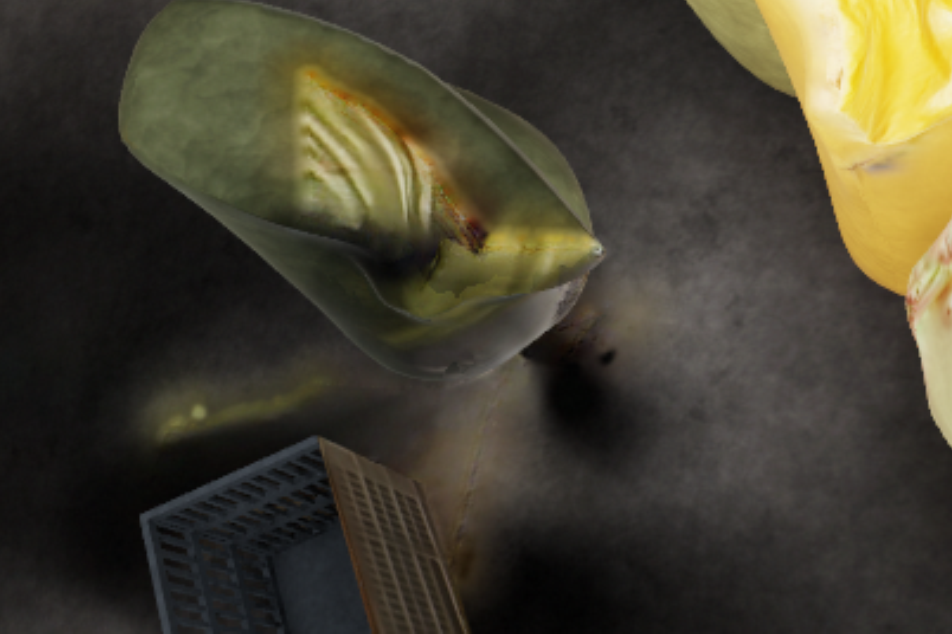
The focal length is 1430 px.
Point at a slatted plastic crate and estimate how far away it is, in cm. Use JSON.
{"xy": [372, 564], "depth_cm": 165.5}
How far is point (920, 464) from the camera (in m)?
1.740
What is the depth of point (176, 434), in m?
2.150
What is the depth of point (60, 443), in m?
2.223
